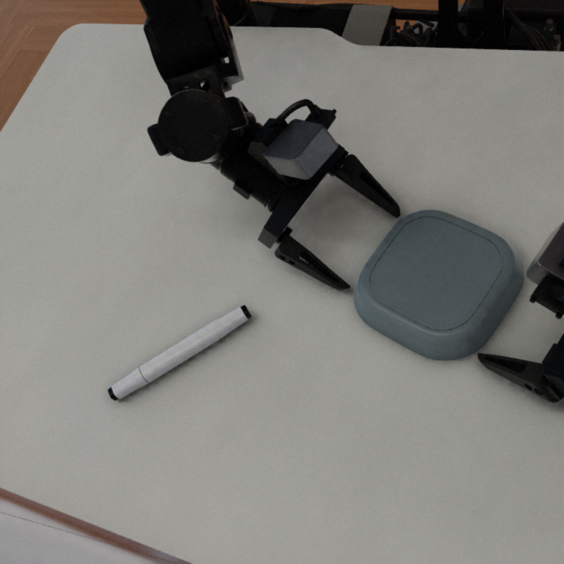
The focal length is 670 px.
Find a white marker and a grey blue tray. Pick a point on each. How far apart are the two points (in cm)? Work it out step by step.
White marker: at (198, 343), depth ≈ 61.3 cm
Grey blue tray: at (435, 271), depth ≈ 57.0 cm
Offset across the image ≈ 21.9 cm
Depth offset = 61.3 - 57.0 = 4.3 cm
Total distance = sqrt(offset across the image^2 + depth offset^2) = sqrt(21.9^2 + 4.3^2) = 22.3 cm
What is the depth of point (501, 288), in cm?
54.8
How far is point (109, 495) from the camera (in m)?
0.582
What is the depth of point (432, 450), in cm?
52.4
